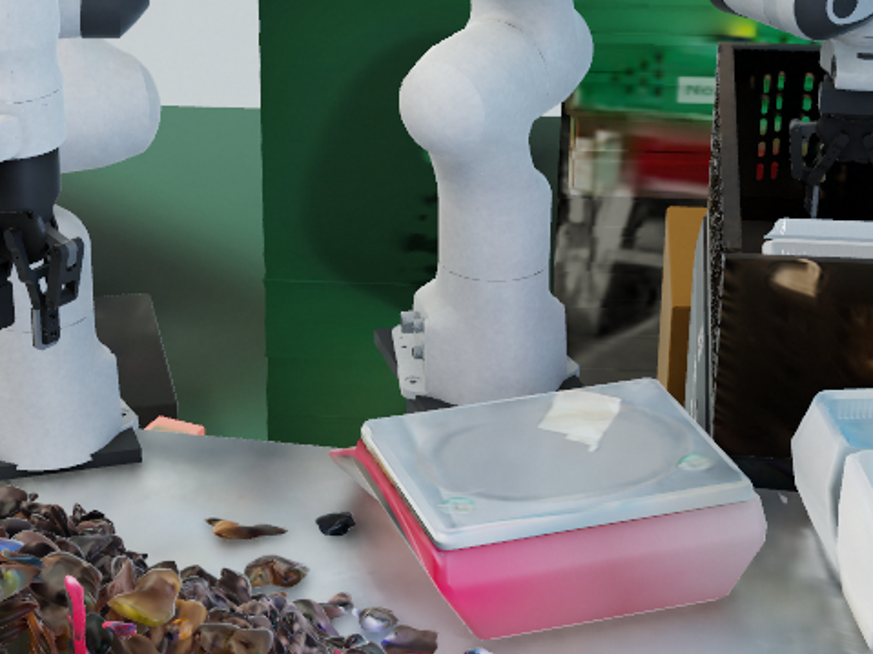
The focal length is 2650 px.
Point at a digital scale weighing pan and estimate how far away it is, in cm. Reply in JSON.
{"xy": [527, 449], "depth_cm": 237.2}
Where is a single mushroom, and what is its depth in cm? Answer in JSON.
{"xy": [163, 582], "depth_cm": 208.0}
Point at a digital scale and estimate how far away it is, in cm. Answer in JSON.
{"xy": [673, 551], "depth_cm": 229.7}
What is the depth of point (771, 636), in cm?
229.9
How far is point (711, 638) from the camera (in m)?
2.297
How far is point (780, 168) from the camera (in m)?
3.040
